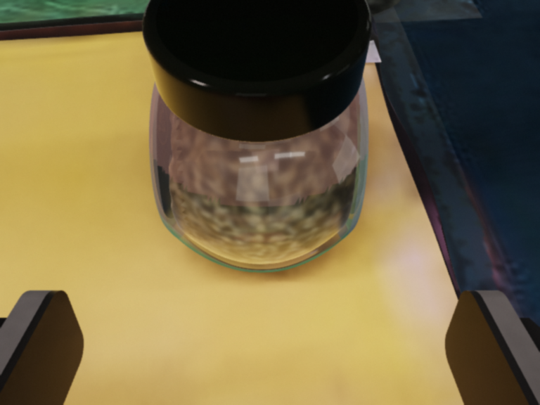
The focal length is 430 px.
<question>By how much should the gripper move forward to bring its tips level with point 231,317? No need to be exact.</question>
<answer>roughly 5 cm</answer>
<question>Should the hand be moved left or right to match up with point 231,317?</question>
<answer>left</answer>
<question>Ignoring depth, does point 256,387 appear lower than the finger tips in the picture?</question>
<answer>yes</answer>
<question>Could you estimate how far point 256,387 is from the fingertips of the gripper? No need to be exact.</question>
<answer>roughly 8 cm</answer>
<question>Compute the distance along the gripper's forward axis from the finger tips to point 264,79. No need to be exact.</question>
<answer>roughly 3 cm</answer>
